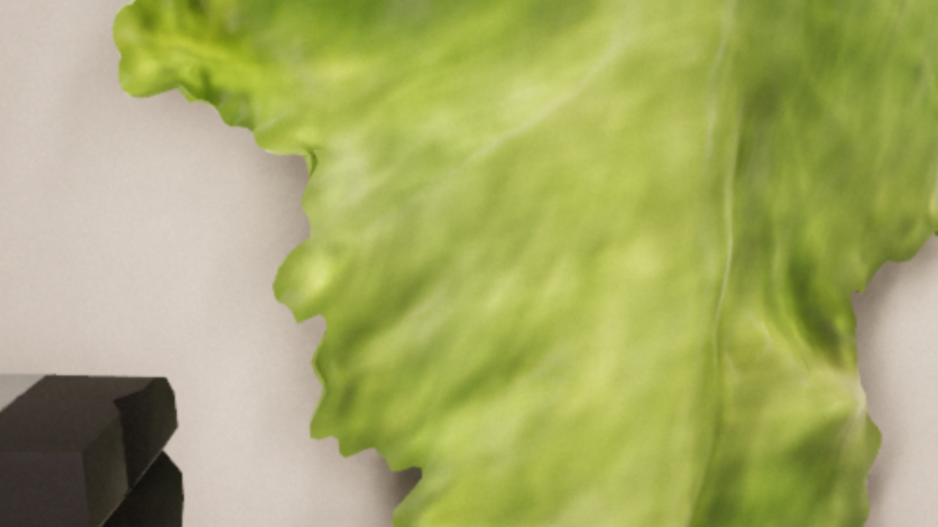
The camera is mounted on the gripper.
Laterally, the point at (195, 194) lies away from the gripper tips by 5 centimeters left.
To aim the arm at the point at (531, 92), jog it 1 centimeter left and 3 centimeters up.
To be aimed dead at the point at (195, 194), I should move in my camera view up.
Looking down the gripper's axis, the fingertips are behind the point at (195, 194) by 4 centimeters.
